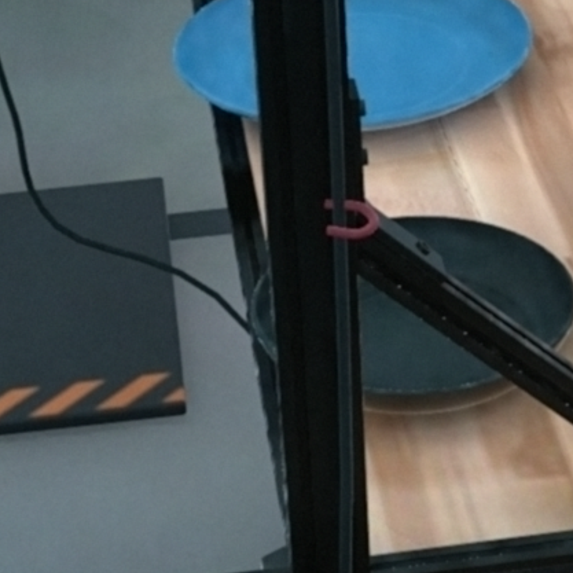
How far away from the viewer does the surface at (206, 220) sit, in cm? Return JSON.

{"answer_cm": 303}

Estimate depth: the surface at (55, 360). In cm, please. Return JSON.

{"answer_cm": 273}

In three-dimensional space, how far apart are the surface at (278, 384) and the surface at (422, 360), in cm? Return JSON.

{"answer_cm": 27}

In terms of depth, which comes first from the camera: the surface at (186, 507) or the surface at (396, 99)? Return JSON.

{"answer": "surface at (396, 99)"}

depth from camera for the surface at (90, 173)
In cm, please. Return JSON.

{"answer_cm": 316}

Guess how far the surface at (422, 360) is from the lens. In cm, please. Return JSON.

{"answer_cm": 130}

